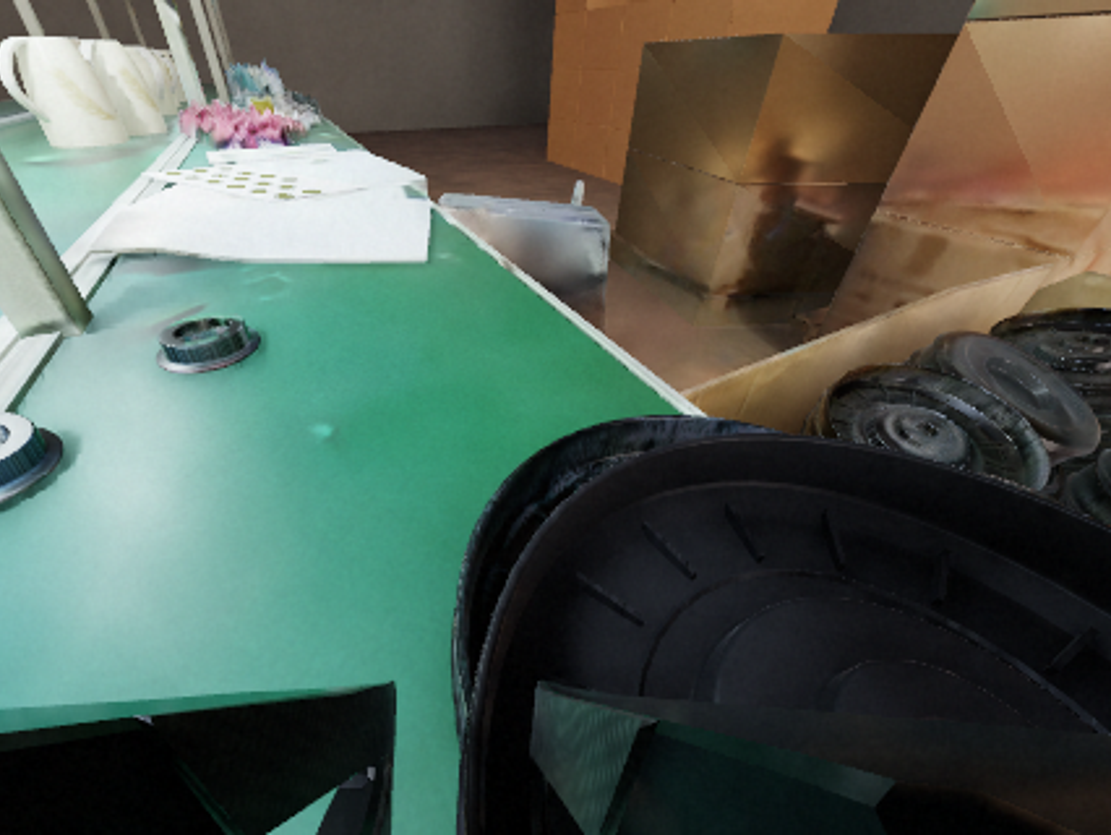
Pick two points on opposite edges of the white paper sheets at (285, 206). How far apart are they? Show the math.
Physical size ≈ 35.0 cm
Opposite edges: (117, 211), (429, 203)
Apparent size = √((429 − 117)² + (211 − 203)²) = 312 px
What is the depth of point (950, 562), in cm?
10.6
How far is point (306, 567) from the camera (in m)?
0.17
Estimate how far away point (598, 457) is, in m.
0.16
